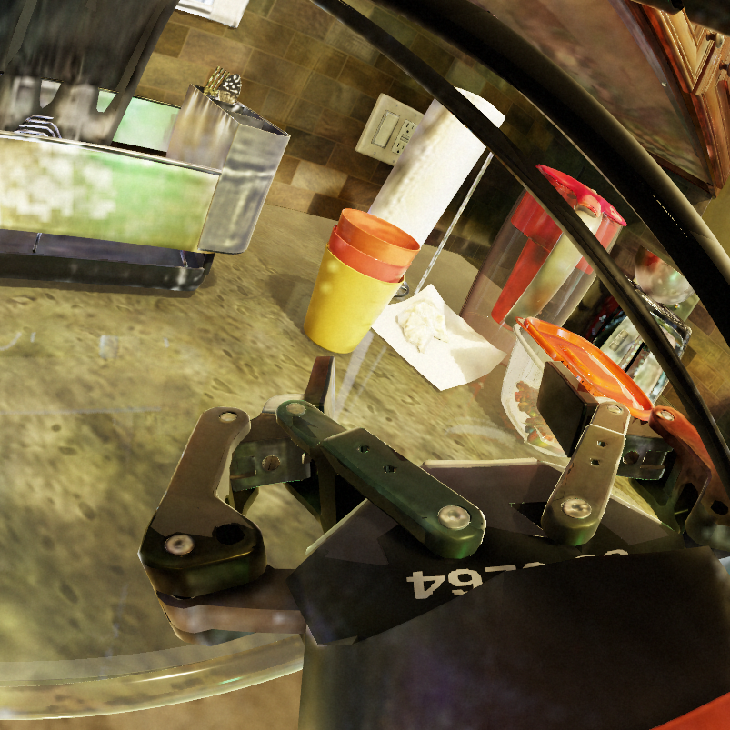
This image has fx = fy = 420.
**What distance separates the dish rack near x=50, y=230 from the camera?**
23.2 cm.

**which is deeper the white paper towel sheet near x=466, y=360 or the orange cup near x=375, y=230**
The white paper towel sheet.

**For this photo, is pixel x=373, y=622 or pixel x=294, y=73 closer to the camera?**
Pixel x=373, y=622.

